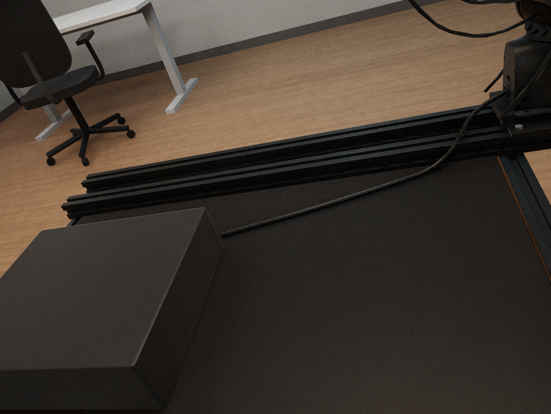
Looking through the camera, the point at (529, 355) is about 378 mm away.
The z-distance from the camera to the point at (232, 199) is 707 mm.
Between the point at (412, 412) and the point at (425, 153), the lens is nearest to the point at (412, 412).
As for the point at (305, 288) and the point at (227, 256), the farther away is the point at (227, 256).
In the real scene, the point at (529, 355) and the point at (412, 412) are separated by 109 mm, point to point.
